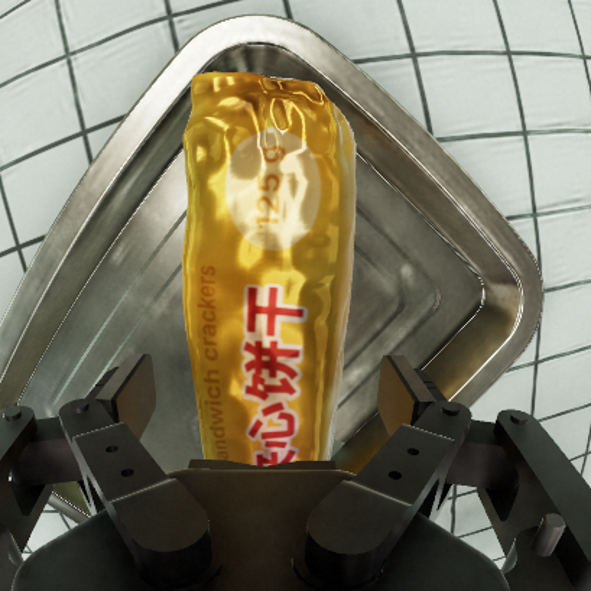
Question: How far do I shift left or right to line up with the spot at column 129, row 88?
Answer: 5.5 cm to the left

Question: Lateral offset direction of the spot at column 188, row 7 relative to the TCP: left or right?
Answer: left

